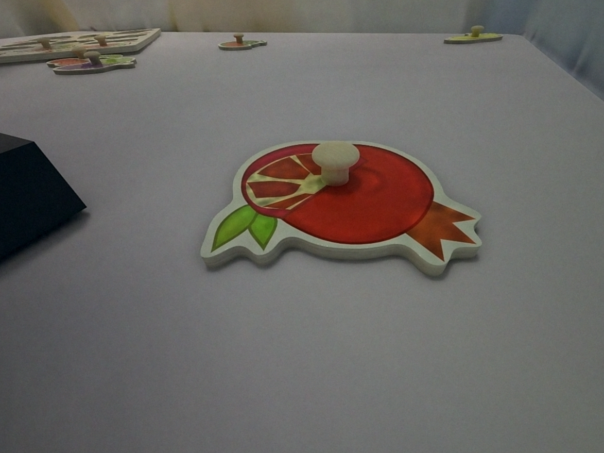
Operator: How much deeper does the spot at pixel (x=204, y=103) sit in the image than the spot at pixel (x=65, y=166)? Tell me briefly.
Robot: 5.0 centimeters more distance.
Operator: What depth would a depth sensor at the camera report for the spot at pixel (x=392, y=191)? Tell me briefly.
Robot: Somewhere near 6.6 centimeters.
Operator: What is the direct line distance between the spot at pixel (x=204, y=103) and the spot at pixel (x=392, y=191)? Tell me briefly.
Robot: Around 13.0 centimeters, point to point.
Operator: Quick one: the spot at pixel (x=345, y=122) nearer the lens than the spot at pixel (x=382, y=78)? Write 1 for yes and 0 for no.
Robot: 1
